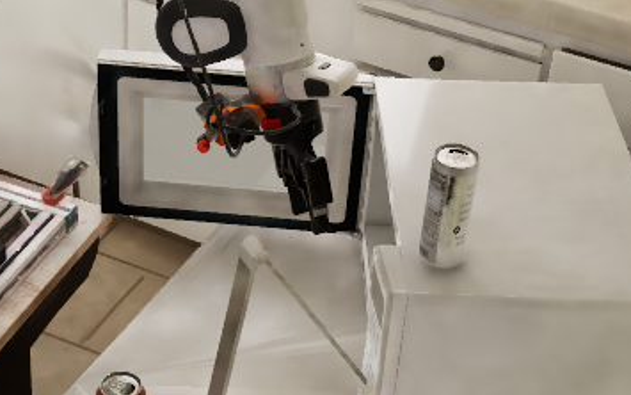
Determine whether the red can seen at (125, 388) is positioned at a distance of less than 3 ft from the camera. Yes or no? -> no
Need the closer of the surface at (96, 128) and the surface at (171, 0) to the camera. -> surface at (171, 0)
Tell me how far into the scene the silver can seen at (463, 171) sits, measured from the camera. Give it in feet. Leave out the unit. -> 5.5
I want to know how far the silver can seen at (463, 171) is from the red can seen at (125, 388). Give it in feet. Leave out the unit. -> 1.7
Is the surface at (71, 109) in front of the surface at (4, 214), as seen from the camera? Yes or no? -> no
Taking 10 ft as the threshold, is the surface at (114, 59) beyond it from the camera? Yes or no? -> no
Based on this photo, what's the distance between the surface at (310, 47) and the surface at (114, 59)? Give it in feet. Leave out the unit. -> 1.8
